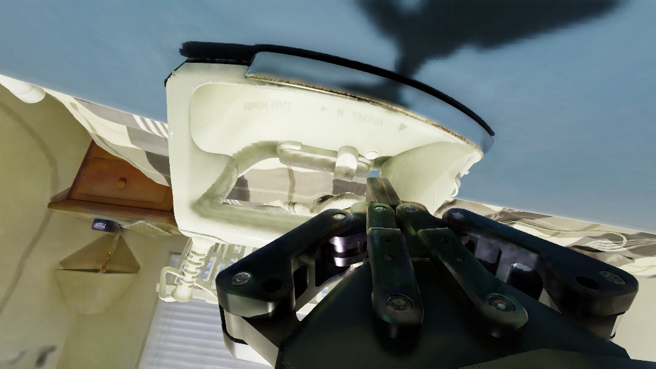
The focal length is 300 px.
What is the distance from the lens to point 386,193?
146 millimetres

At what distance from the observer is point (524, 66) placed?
0.598 feet

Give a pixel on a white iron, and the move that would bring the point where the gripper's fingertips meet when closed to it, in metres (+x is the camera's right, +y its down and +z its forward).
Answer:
(329, 113), offset (-0.027, -0.053, 0.025)

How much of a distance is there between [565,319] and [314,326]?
0.07m

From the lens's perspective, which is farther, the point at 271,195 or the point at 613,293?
the point at 271,195

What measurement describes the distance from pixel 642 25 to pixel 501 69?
0.06 meters

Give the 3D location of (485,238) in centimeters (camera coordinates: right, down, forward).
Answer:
(5.9, 2.0, 11.2)

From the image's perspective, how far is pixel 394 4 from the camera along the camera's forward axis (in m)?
0.16

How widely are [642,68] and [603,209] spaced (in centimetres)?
29.6

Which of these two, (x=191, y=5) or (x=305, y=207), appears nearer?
(x=191, y=5)

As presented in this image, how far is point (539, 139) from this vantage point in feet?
0.83

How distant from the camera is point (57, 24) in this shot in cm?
20.2

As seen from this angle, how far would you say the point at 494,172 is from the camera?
327 mm

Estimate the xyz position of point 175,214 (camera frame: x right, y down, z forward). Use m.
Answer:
(-0.097, 0.019, 0.190)

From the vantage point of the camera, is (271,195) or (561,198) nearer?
(561,198)

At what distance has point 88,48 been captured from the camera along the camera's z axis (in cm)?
22.1

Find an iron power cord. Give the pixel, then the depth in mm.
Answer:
[198, 244], 201 mm

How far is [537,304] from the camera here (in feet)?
0.27

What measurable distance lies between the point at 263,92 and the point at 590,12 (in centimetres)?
17.6
